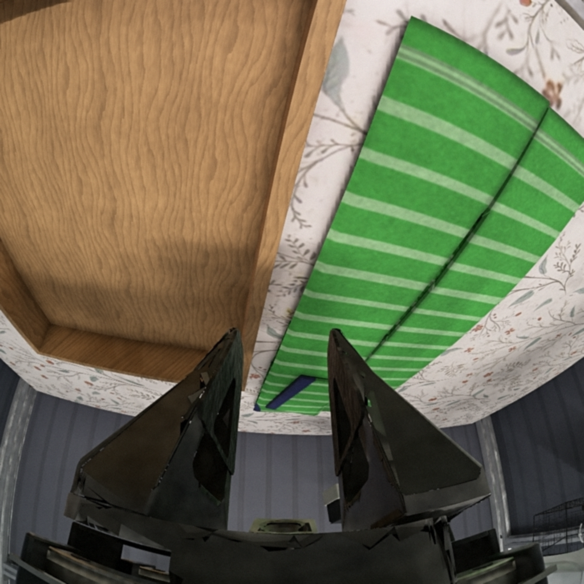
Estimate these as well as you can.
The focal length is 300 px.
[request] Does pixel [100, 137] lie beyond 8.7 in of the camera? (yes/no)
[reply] no
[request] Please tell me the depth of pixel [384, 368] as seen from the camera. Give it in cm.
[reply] 30
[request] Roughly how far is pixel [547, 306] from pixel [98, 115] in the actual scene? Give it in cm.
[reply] 41
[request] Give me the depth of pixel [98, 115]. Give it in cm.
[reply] 10
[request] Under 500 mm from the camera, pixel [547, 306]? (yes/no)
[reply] yes
